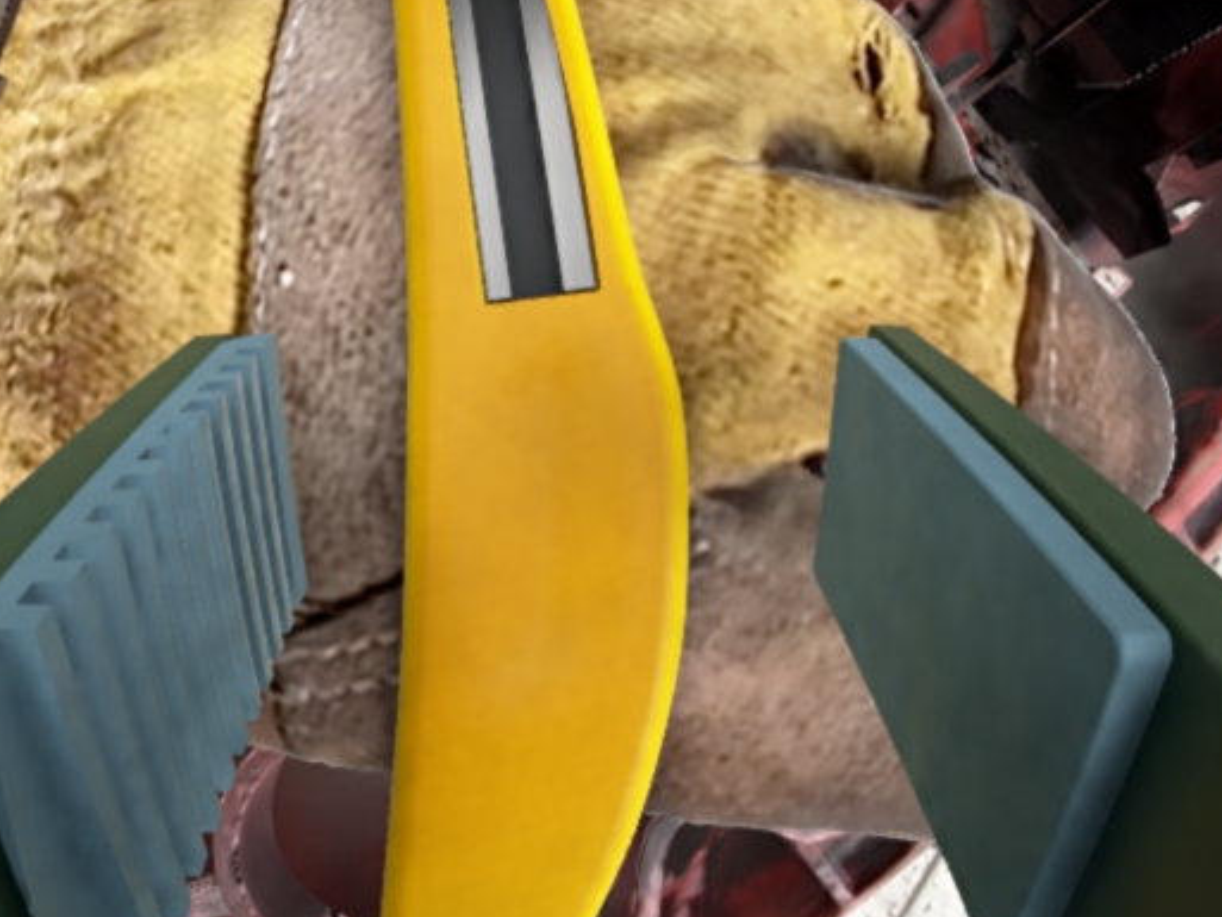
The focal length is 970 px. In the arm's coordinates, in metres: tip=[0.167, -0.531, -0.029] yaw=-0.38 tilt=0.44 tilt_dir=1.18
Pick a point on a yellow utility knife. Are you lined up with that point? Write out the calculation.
Yellow utility knife: at (496, 163)
Going straight down, the gripper lands at: (552, 462)
Error right in the image ≈ -0.005 m
Error up in the image ≈ 0.029 m
Image right, in the arm's axes = (cos(yaw), sin(yaw)) = (cos(-0.38), sin(-0.38)) = (0.929, -0.371)
Image up, in the arm's axes = (-sin(yaw), cos(yaw)) = (0.371, 0.929)
Move = error right × image right + error up × image up = -0.005 × (0.929, -0.371) + 0.029 × (0.371, 0.929) = (0.006, 0.029) m
Target = tip + move = (0.167, -0.531) + (0.006, 0.029) = (0.173, -0.502) m
Length of the move = √(0.006² + 0.029²) = 0.030 m
Lined up (within 0.02 m)? 0.030 ≥ 0.02, so no
